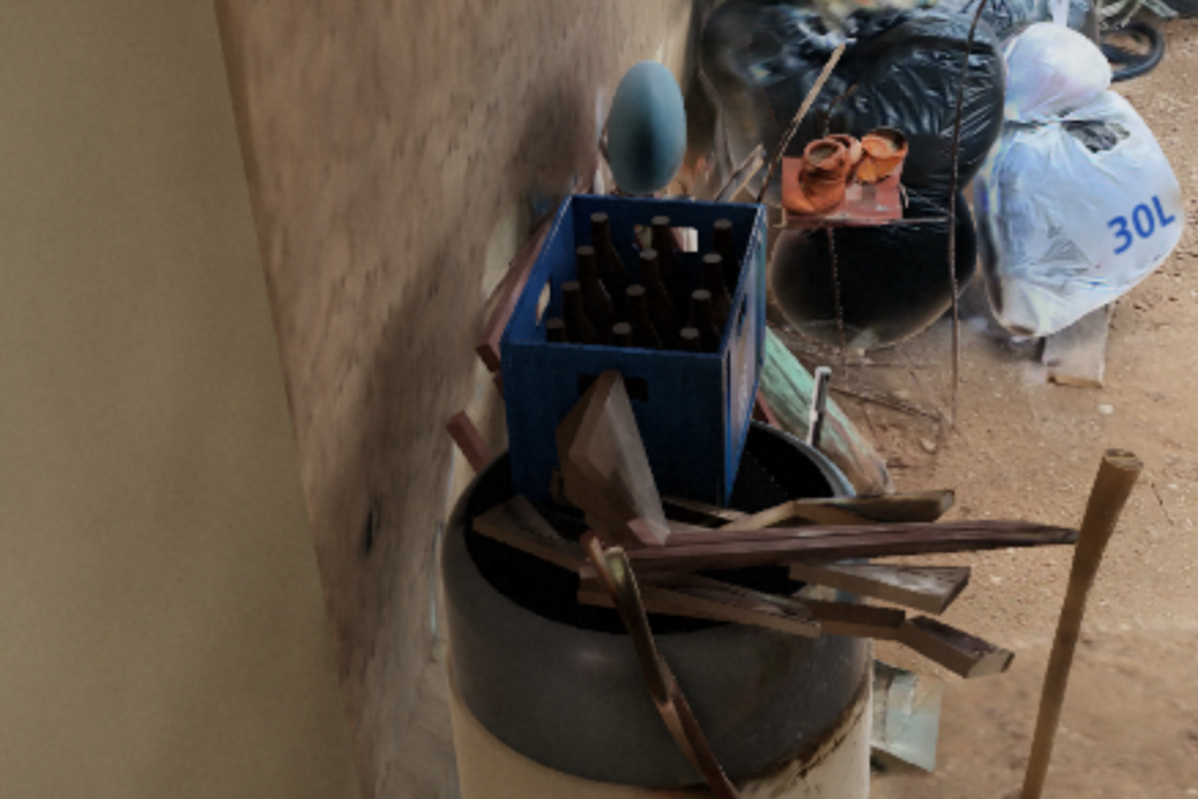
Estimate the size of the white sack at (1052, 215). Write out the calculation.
Physical span ~ 44.8 cm
Opposite edges: (979, 252), (1166, 158)
Span in the image = sqrt((1166 - 979)**2 + (252 - 158)**2) = 209 px
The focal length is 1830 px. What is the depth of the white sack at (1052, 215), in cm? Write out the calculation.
Distance from the camera = focal length * physical span / span in the image = 1830 * 44.8 / 209 = 392.3 cm
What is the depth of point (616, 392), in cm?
223.8
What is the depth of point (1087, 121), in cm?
401.7
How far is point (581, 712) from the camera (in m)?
2.228
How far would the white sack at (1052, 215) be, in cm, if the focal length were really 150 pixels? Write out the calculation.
Distance from the camera = focal length * physical span / span in the image = 150 * 44.8 / 209 = 32.2 cm
